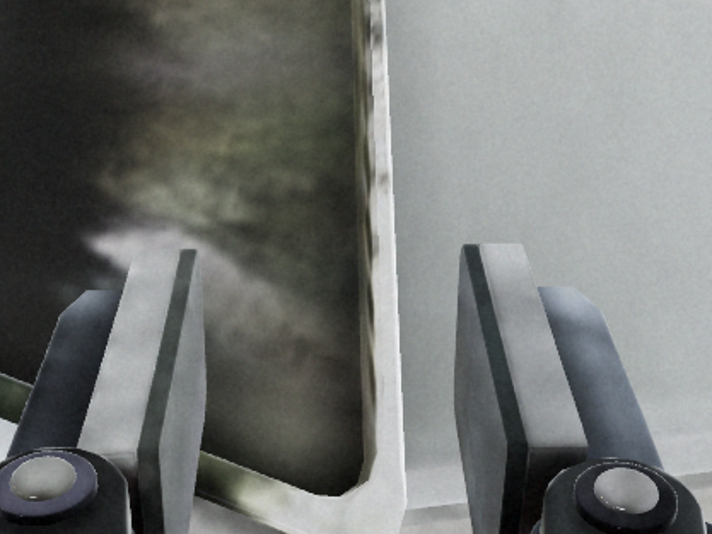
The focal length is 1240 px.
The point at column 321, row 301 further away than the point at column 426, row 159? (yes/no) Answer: no
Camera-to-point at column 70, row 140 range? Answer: ~19.6 centimetres
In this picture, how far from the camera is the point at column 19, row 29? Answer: ~20.5 centimetres
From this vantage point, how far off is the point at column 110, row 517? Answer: ~8.8 centimetres
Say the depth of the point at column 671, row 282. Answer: ~22.5 centimetres
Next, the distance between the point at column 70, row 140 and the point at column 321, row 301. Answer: ~4.9 centimetres
